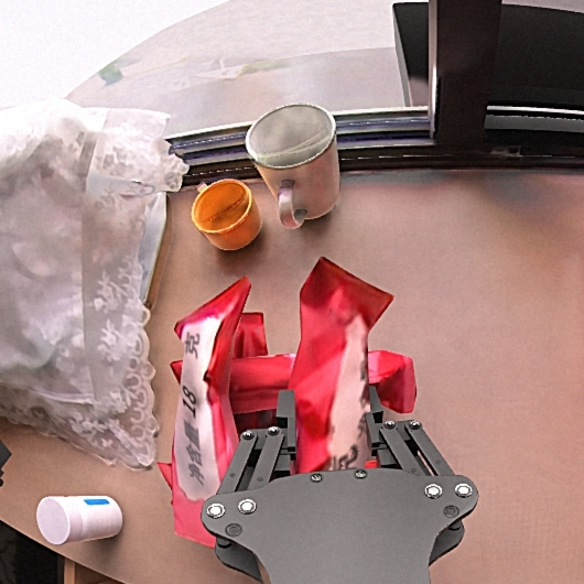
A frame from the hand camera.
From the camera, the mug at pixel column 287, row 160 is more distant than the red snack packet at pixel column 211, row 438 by 0.188 m.
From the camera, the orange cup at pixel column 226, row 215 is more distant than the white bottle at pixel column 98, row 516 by 0.144 m.
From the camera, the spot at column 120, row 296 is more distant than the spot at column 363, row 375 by 0.217 m.
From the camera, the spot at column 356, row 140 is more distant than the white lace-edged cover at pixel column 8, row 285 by 0.109 m.
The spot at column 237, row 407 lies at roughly 0.271 m from the camera.
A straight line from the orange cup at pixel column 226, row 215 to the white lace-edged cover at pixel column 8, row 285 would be 0.258 m long.
